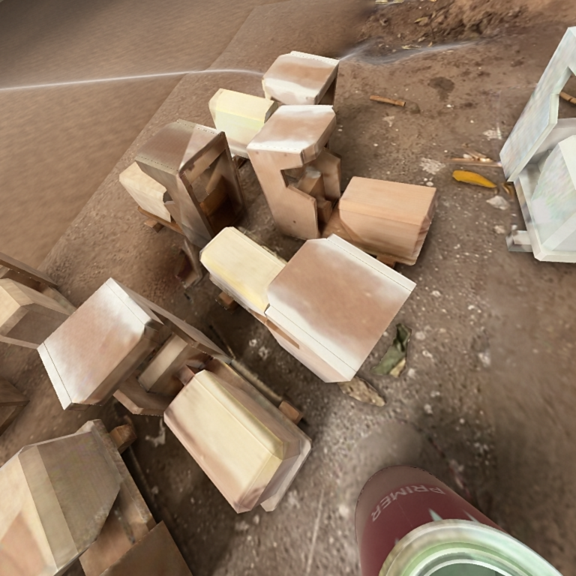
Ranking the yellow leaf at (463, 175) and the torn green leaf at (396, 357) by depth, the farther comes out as the yellow leaf.
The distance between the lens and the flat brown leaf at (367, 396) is 308 mm.
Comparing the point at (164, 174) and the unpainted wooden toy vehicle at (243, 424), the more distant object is the point at (164, 174).
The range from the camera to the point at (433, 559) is 141 mm.
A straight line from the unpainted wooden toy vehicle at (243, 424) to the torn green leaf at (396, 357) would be 209 mm long.
